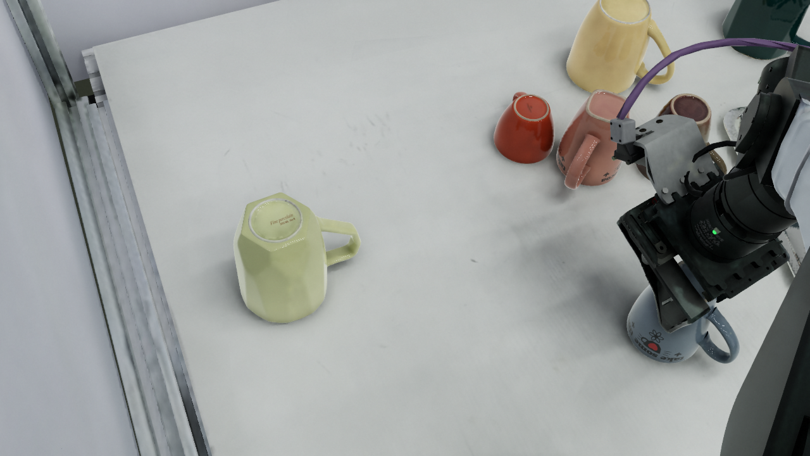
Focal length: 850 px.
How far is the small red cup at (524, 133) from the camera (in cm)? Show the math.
Real span ~ 7.4 cm
Opposite edges: (517, 162), (534, 95)
Span in pixels = sqrt((534 - 517)**2 + (162 - 95)**2) = 69 px
Depth = focal length * real span / span in pixels = 850 * 7.4 / 69 = 91.2 cm
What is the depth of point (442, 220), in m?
0.88
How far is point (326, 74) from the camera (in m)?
0.98
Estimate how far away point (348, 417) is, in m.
0.75
